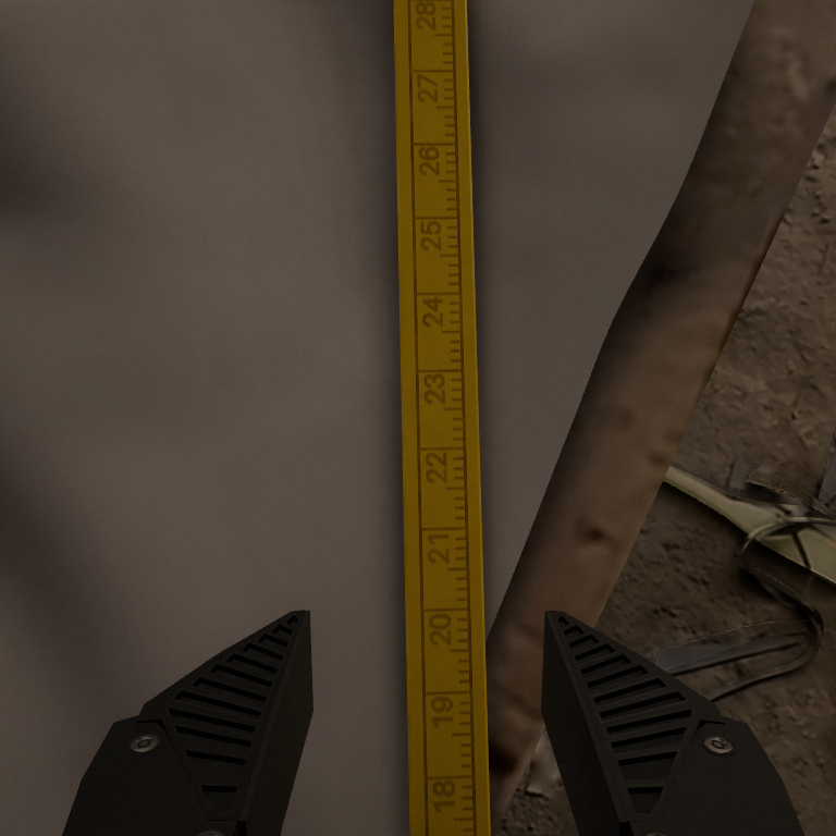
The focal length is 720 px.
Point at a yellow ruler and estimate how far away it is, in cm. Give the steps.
Location: (446, 300)
Opposite edges: (401, 418), (478, 417)
Size in the image = √((478 − 401)² + (418 − 417)²) = 77 px
True size ≈ 2.5 cm
Depth = focal length × true size / size in the image = 720 × 2.5 / 77 = 23.4 cm
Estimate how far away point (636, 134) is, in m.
0.246
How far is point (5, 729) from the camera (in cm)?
24.0
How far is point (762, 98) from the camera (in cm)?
26.7
